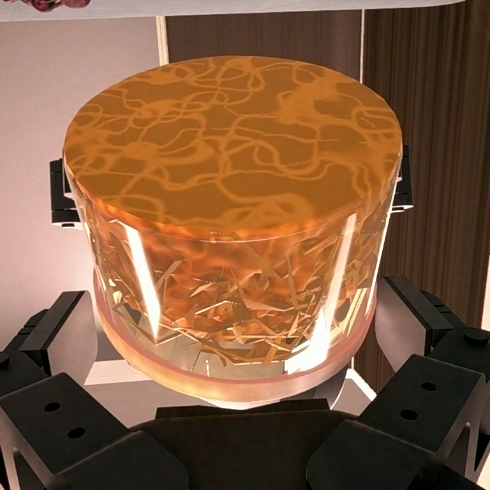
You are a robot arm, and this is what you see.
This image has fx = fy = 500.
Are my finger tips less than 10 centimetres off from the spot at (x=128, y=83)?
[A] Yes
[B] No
A
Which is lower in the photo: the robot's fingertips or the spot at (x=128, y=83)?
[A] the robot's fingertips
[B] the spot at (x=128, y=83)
A
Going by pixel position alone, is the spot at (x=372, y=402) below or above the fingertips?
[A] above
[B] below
B
